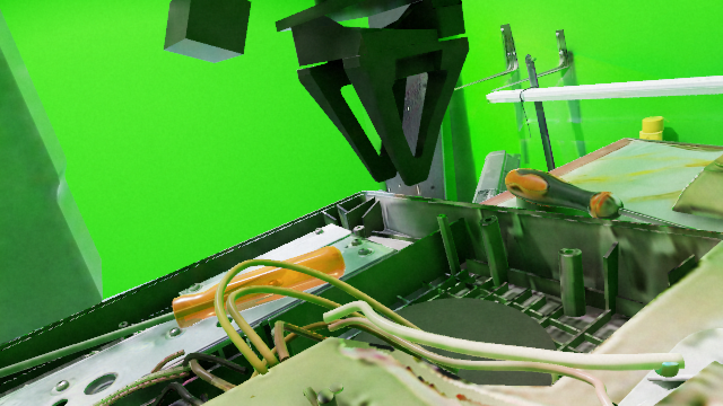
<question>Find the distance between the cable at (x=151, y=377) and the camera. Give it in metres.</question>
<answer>About 0.210 m</answer>
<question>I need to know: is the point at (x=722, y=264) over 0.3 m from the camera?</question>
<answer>No</answer>
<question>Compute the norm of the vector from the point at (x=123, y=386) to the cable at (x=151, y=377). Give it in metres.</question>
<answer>About 0.015 m</answer>
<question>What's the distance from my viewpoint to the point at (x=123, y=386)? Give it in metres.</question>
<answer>About 0.214 m</answer>
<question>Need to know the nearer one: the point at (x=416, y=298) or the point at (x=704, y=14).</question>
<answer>The point at (x=416, y=298)</answer>
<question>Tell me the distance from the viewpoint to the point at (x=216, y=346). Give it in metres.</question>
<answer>About 0.229 m</answer>
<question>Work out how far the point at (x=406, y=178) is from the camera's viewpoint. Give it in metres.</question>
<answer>About 0.272 m</answer>
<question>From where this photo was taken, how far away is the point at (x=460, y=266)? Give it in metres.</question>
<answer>About 0.292 m</answer>
